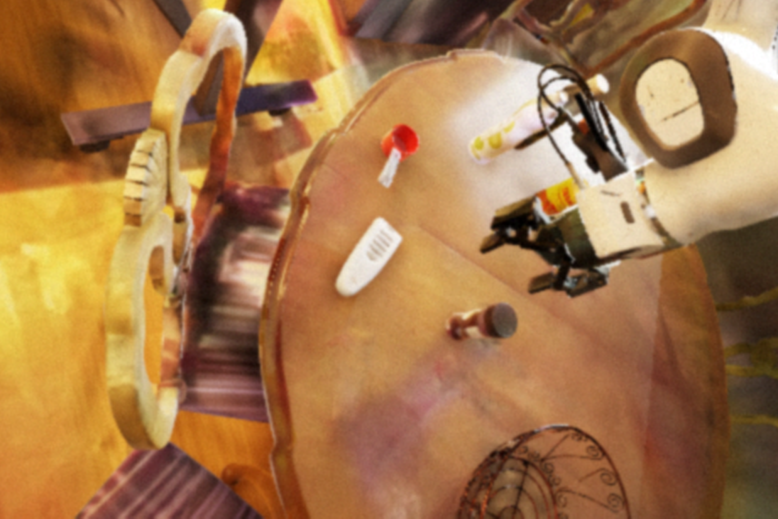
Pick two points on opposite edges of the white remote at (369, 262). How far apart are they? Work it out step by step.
True size ≈ 4.7 cm
Edges: (353, 250), (380, 270)
Apparent size = √((380 - 353)² + (270 - 250)²) = 34 px
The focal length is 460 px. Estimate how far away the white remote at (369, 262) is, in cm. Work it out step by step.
Distance = focal length × true size / apparent size = 460 × 4.7 / 34 = 63.6 cm
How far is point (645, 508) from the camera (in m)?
0.905
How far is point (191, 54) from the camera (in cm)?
45.4
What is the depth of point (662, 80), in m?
0.375
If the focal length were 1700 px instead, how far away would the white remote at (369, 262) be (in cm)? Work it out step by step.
Distance = focal length × true size / apparent size = 1700 × 4.7 / 34 = 235.0 cm
